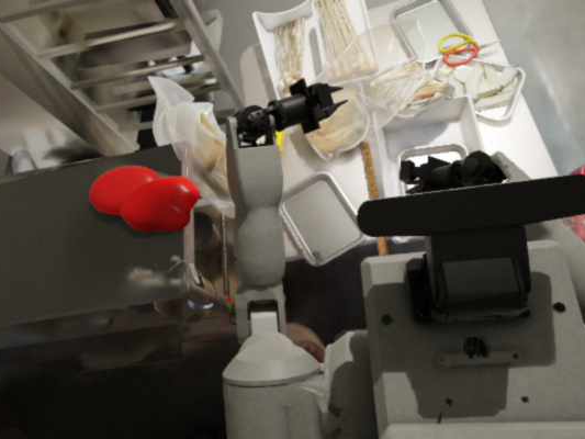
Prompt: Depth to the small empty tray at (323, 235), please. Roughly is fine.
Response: The small empty tray at (323, 235) sits about 121 cm away.

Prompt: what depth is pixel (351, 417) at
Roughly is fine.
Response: Somewhere near 44 cm.

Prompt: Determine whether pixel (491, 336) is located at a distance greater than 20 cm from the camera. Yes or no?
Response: yes

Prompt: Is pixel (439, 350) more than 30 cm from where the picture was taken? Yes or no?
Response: yes

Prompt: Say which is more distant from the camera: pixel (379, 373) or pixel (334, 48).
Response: Pixel (334, 48), I'd say.

